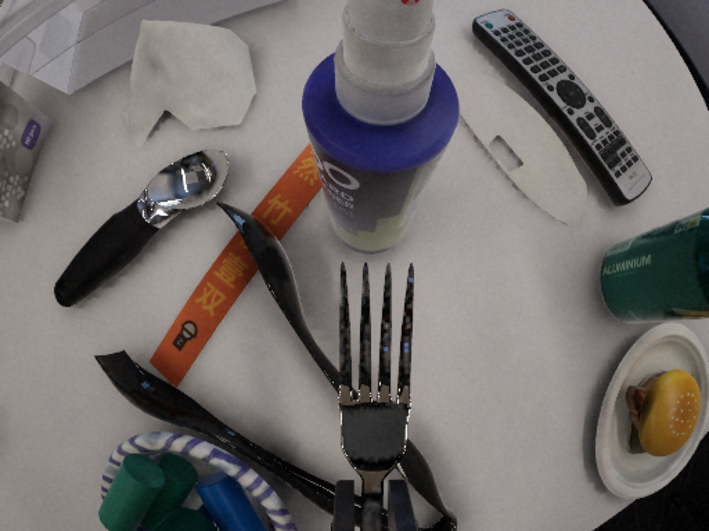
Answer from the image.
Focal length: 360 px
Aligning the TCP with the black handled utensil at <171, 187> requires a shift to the left.
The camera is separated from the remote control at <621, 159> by 22 cm.
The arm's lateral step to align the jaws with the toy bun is 23 cm right.
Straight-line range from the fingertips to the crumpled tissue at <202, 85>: 28 cm.
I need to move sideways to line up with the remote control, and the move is 21 cm right.
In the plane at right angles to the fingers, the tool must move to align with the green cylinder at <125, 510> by 15 cm left and 7 cm down.
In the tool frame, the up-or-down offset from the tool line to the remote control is 17 cm up.
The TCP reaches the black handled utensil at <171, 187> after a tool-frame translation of 14 cm left, 14 cm up and 12 cm forward.
